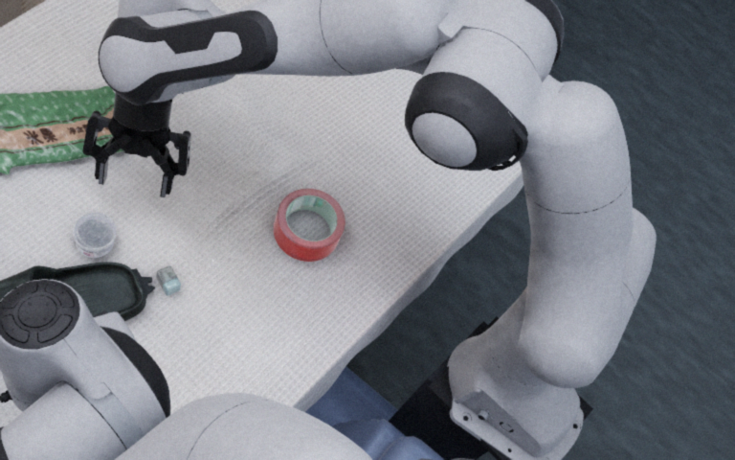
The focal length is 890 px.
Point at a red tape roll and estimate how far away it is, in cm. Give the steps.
Pixel: (334, 221)
Opposite edges: (297, 259), (320, 190)
Apparent span = sqrt((320 - 297)^2 + (259 - 190)^2) = 73 px
Real span ≈ 11.4 cm
Depth = focal length * real span / apparent span = 890 * 11.4 / 73 = 139.0 cm
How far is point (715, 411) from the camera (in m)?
2.281
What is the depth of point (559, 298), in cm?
97.6
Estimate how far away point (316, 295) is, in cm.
135.5
